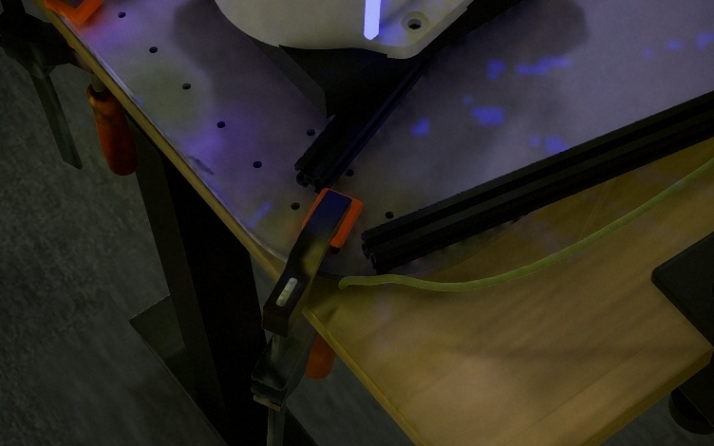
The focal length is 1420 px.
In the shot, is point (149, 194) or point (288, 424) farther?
point (288, 424)

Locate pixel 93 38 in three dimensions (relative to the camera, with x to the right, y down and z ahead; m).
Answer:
(-0.172, -0.121, 0.930)

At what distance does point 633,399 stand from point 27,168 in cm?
127.1

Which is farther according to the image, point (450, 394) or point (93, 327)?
point (93, 327)

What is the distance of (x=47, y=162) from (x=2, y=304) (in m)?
0.22

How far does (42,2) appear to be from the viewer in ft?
3.16

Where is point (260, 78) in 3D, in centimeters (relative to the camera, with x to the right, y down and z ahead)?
(-6.1, -9.2, 90.3)

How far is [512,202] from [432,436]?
14.6 centimetres

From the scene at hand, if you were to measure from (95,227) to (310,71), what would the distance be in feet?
3.38

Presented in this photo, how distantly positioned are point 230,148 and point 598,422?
0.28 metres

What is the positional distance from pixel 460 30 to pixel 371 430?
0.84 meters

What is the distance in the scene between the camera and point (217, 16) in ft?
3.07

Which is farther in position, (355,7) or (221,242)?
(221,242)

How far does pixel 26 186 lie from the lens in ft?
6.12

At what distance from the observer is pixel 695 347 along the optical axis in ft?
2.57

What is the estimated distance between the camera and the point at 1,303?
176.3 cm

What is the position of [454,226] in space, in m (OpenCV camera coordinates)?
(0.055, 0.002, 0.807)

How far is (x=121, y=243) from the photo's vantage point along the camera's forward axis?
71.14 inches

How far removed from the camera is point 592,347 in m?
0.79

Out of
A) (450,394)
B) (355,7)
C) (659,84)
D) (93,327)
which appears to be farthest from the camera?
(93,327)

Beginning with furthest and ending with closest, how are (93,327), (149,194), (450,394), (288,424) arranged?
1. (93,327)
2. (288,424)
3. (149,194)
4. (450,394)

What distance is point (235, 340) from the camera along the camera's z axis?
1.38 metres

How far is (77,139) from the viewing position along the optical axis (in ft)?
6.26
